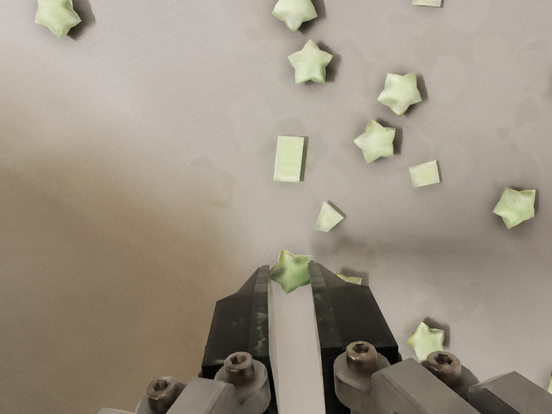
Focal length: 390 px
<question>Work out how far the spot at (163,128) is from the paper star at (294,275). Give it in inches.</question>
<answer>Roughly 3.0 in in a straight line.</answer>
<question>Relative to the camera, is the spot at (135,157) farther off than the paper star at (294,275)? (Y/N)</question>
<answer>Y.</answer>
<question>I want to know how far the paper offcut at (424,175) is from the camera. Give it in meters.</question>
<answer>Looks like 0.151 m.</answer>
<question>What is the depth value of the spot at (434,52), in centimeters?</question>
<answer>Close to 14.5 cm.</answer>
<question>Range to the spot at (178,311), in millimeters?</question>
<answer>163 mm from the camera.</answer>
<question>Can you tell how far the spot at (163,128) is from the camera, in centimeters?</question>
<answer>The spot at (163,128) sits about 15.0 cm away.</answer>
